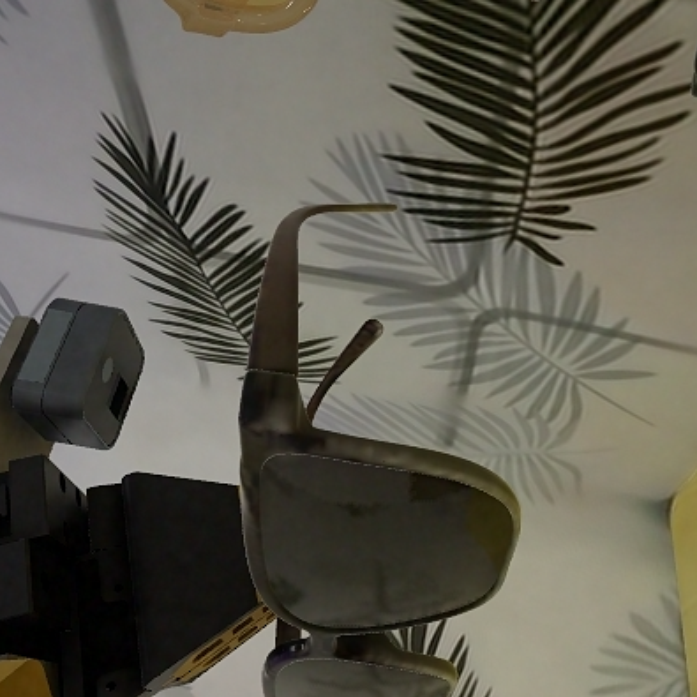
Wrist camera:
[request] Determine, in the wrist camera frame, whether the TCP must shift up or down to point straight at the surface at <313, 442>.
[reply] up
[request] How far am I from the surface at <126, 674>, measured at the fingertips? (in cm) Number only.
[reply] 13.3
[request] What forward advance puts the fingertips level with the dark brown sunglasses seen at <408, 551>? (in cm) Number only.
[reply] 3.1
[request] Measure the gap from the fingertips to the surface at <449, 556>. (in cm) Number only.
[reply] 3.5
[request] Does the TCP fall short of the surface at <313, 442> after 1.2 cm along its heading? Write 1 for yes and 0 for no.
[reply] 1
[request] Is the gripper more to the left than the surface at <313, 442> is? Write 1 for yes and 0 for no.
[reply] 0
